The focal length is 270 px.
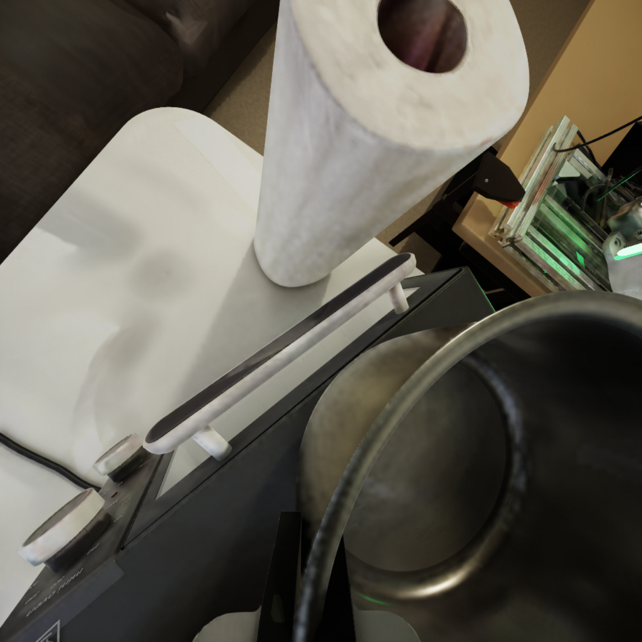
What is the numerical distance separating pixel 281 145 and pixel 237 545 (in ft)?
0.736

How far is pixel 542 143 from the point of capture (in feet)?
1.644

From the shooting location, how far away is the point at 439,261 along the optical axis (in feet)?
3.869

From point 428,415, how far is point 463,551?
75mm

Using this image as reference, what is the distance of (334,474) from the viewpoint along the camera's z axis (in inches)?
2.63

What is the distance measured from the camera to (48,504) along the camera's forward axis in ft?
0.946

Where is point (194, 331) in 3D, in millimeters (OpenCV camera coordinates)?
(-159, 14, 338)

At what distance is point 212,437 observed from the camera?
15.5cm

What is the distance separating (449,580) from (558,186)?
1.903ft

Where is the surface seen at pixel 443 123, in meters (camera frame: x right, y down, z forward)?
(0.051, -0.082, 0.112)

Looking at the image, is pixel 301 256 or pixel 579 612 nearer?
pixel 579 612

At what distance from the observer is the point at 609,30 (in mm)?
603

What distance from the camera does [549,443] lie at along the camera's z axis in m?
0.139

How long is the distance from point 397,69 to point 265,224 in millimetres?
165

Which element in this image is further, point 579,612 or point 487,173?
point 487,173

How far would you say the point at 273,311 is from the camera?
1.200 feet

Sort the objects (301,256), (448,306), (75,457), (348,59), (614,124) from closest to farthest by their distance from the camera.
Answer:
(348,59), (448,306), (301,256), (75,457), (614,124)
